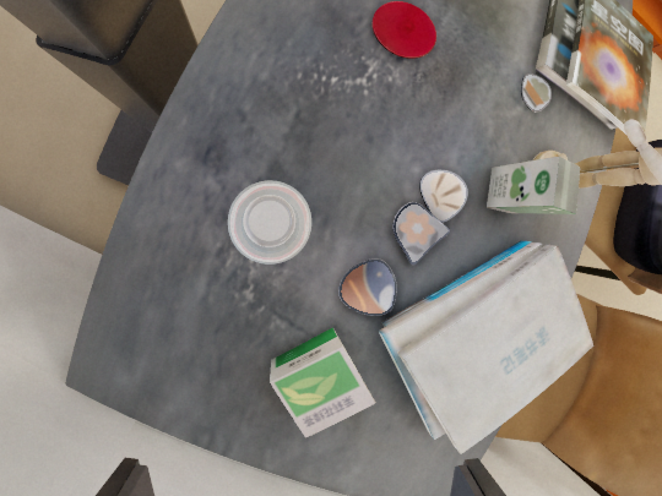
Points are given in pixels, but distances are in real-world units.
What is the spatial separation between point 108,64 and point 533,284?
1.917 ft

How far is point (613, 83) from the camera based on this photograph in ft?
1.518

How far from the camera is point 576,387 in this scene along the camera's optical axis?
33.35 inches

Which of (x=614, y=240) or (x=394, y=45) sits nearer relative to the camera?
(x=394, y=45)

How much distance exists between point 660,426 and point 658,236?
0.431m

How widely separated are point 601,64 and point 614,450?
0.824m

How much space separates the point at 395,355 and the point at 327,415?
98mm

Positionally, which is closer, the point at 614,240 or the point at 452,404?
the point at 452,404

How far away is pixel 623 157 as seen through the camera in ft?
1.164

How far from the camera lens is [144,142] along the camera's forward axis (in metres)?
1.079

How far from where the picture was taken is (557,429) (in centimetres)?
84.1

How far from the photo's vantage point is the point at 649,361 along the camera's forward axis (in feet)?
2.280

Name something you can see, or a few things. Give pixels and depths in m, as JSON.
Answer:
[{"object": "red round coaster", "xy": [411, 25], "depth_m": 0.454}, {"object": "orange blue rounded disc", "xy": [379, 282], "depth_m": 0.460}]

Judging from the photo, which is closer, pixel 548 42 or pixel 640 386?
pixel 548 42

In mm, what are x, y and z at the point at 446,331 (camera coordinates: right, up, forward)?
(123, -86, 399)

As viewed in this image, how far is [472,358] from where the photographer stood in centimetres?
40.4

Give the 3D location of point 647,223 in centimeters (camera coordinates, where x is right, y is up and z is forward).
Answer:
(73.1, 7.6, 71.1)

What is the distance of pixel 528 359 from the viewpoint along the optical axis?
0.412m
